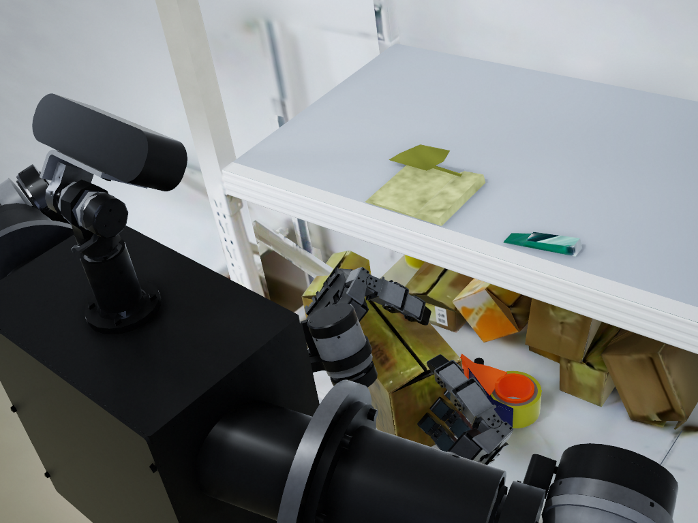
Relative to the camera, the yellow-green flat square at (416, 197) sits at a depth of 1.3 m.
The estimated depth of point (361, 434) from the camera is 0.7 m.
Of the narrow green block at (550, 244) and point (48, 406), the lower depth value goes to point (48, 406).
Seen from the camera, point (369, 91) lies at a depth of 1.6 m.
